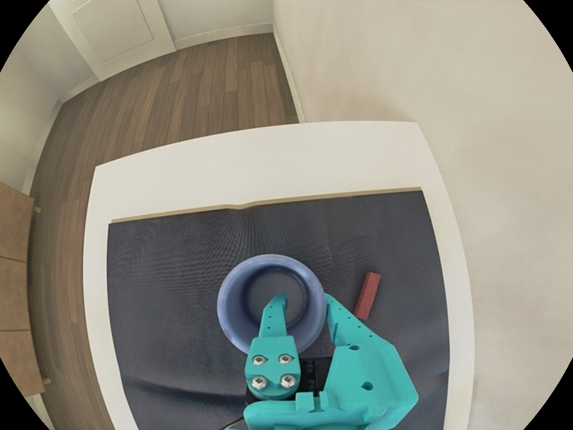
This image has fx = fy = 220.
**How long would a straight line from the red block at 369,293 to the surface at 292,222 be?**
~101 millimeters

**Range to the surface at 493,186?**
~153 millimeters

**which one is more distant the surface at 516,290 or the surface at 258,124**
the surface at 258,124

**How far off is the surface at 493,186 from the surface at 232,312?**
~268 millimeters

